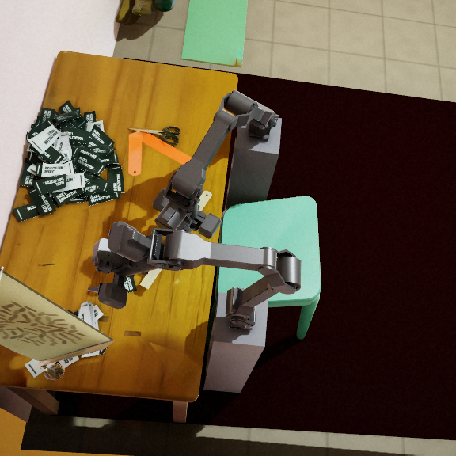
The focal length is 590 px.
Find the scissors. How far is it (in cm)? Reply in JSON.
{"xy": [165, 131], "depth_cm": 181.8}
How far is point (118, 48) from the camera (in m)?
2.859
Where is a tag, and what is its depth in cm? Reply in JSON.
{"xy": [84, 158], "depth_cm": 171.0}
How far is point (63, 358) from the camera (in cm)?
113.1
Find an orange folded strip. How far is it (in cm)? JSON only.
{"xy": [141, 137], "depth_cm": 180.3}
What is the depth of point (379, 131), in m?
2.882
